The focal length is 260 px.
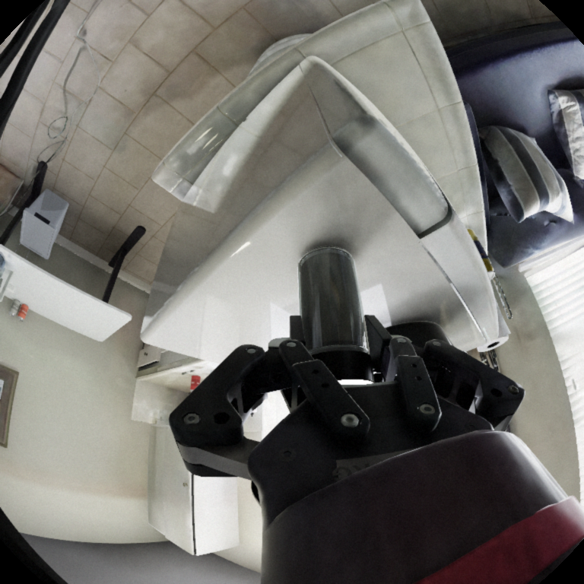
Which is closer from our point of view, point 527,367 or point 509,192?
point 509,192

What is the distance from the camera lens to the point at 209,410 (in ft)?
0.249

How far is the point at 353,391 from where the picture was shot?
0.300 feet

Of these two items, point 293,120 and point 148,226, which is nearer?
point 293,120

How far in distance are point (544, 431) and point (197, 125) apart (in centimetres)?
162.9

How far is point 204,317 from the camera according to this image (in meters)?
0.268

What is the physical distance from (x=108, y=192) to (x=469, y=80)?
2.070 meters

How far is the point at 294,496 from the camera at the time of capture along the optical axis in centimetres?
5.0

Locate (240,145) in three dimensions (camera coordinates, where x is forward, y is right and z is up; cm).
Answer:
(27.6, -6.1, 17.4)

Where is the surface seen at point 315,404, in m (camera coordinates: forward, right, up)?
(0.079, 0.007, -0.036)

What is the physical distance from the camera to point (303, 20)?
699 mm

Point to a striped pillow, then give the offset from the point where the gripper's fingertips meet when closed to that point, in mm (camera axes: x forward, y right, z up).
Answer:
(532,169), offset (428, 851, 469)

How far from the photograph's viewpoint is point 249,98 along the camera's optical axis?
12.93 inches

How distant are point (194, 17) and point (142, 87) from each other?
17.39 inches

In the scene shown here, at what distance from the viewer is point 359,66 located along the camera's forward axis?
284 millimetres

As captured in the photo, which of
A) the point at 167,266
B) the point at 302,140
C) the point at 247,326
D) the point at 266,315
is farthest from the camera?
the point at 167,266

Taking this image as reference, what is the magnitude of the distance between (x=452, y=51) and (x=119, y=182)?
2.032 m

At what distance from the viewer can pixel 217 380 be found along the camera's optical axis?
0.301 feet
